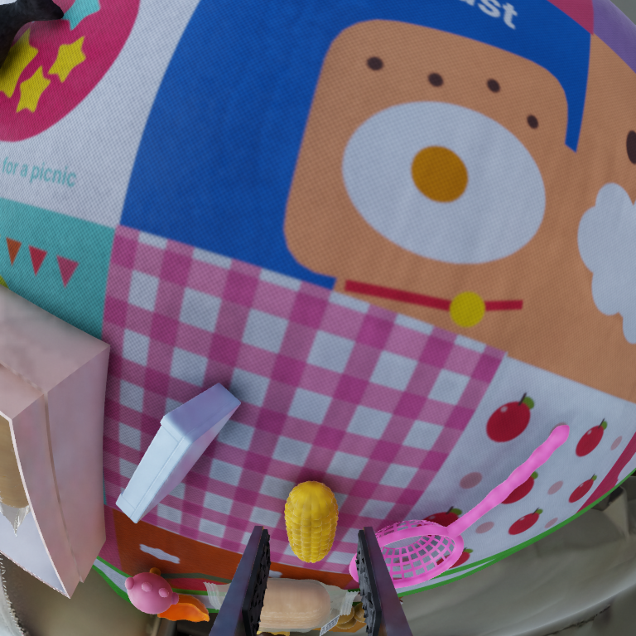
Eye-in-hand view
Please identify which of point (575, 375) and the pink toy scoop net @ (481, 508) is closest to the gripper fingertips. the pink toy scoop net @ (481, 508)
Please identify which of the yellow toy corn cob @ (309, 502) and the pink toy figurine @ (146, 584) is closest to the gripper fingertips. the yellow toy corn cob
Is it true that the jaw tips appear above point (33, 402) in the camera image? no
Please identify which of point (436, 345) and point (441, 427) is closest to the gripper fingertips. point (441, 427)
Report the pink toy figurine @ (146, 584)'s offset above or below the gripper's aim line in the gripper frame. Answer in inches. 3.8 in down
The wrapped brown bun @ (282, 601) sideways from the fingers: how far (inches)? 0.9 in left
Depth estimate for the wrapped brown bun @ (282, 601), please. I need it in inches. 6.7 in
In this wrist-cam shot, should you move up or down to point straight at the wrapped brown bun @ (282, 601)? down
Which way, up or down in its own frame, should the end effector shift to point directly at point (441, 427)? up
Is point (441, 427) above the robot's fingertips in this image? yes
